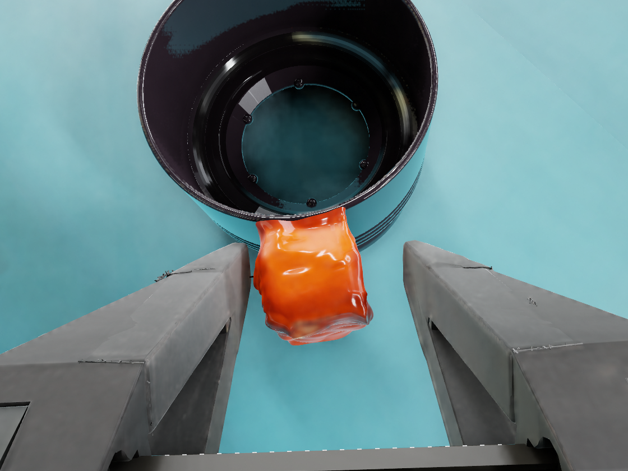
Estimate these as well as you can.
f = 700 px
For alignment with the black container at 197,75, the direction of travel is left.
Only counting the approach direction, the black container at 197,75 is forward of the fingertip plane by 5.8cm.
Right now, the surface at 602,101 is 12.1cm from the gripper tips.
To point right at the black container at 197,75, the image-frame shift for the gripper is up.
